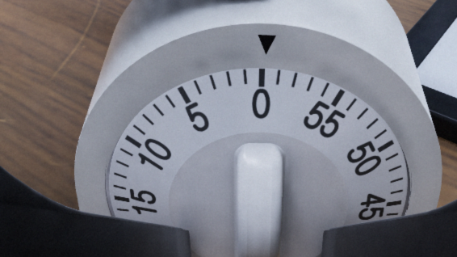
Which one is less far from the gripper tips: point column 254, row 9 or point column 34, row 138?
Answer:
point column 254, row 9
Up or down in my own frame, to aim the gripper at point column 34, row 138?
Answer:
down
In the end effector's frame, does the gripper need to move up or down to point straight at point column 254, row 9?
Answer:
up
